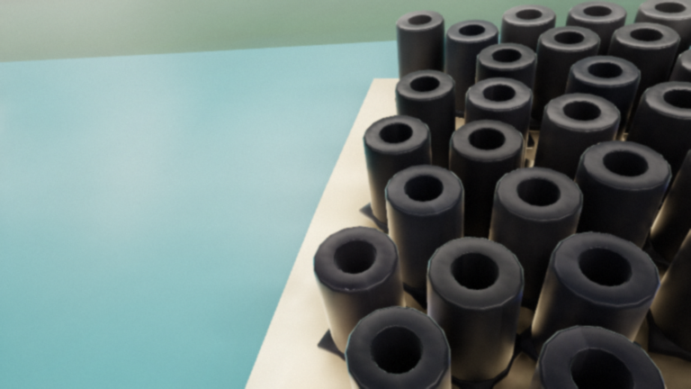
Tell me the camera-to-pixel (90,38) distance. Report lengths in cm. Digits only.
35.3
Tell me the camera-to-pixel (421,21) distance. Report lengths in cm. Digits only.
19.0
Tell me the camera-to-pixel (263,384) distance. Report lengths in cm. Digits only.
12.1
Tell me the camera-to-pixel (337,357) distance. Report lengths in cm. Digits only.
12.4
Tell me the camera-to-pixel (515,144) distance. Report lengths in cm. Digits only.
12.2
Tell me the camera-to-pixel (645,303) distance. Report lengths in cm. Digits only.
8.5
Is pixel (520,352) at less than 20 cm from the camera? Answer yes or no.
yes
